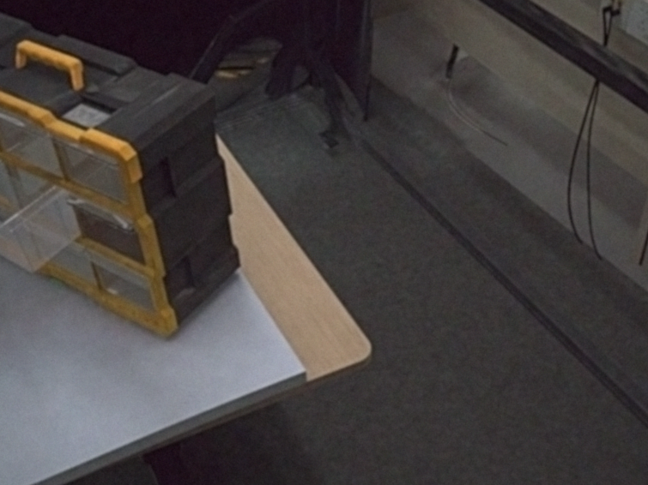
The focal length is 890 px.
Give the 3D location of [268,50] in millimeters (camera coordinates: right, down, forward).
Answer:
(-183, -628, 2936)

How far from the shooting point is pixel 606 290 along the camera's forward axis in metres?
2.04

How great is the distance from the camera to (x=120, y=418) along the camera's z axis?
1092mm

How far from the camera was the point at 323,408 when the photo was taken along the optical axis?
6.001 ft

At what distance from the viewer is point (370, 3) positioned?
2314mm

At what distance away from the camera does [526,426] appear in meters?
1.77

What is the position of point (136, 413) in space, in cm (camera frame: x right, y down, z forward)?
(-23.3, 21.3, 109.7)

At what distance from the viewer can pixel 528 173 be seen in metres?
2.39

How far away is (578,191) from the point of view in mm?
2325

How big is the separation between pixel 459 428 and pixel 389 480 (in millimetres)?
190

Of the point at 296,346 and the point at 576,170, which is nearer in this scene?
the point at 296,346

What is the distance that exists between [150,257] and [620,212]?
4.983 feet

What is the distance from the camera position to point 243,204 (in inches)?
56.36

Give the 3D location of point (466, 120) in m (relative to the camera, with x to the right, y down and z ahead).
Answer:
(0.413, -0.354, 2.582)

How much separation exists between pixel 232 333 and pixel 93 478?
714 mm

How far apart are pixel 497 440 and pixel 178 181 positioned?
3.167 ft

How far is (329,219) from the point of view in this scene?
7.484 feet

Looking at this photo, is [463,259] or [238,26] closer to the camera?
[463,259]

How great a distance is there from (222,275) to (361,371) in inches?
29.14

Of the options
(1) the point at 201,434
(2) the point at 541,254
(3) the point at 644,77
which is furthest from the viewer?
(2) the point at 541,254

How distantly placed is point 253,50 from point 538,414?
1.66m

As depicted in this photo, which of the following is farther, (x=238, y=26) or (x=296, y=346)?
(x=238, y=26)

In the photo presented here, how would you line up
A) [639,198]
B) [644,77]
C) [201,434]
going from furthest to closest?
[639,198] > [201,434] > [644,77]
